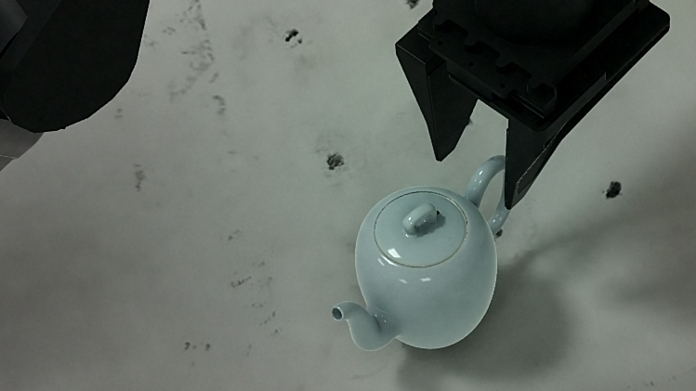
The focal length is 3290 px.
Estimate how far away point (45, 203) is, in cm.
174.2
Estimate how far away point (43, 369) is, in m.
1.68
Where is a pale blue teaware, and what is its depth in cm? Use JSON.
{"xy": [416, 228], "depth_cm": 162.5}
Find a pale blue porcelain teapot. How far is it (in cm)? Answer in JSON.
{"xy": [391, 311], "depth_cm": 163.3}
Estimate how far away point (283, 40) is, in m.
1.80
